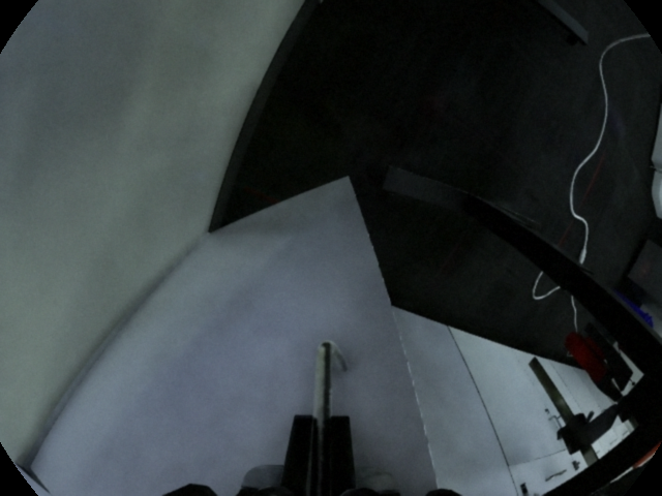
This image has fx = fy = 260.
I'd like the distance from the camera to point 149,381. 184 mm
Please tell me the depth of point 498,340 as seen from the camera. 1059 mm
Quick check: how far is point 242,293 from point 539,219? 1054 mm
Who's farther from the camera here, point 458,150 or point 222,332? Point 458,150
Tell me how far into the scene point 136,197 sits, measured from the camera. 289 mm
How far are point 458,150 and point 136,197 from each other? 816 mm
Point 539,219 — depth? 797 mm
